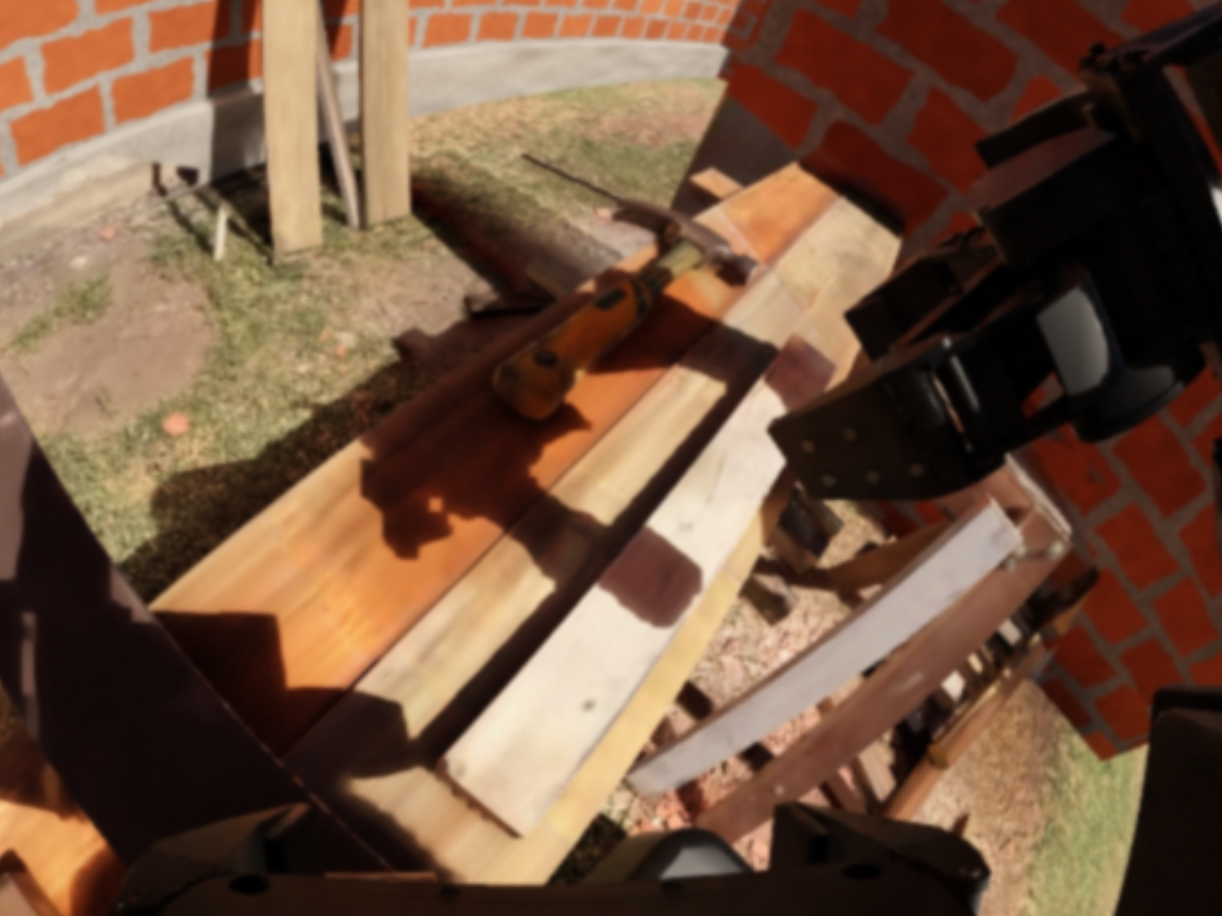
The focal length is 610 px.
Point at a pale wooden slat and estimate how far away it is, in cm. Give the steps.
Location: (654, 567)
Edges: (617, 555), (689, 614)
Span in pixels = sqrt((689 - 617)^2 + (614 - 555)^2) = 93 px
True span: about 4.7 cm
Depth = focal length * true span / span in pixels = 610 * 4.7 / 93 = 30.8 cm
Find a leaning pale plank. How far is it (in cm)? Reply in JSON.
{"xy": [288, 163], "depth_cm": 125.1}
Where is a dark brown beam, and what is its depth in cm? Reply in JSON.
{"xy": [135, 729], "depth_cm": 16.0}
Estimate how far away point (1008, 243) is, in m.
0.102
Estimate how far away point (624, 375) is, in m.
0.406
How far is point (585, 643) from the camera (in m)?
0.270
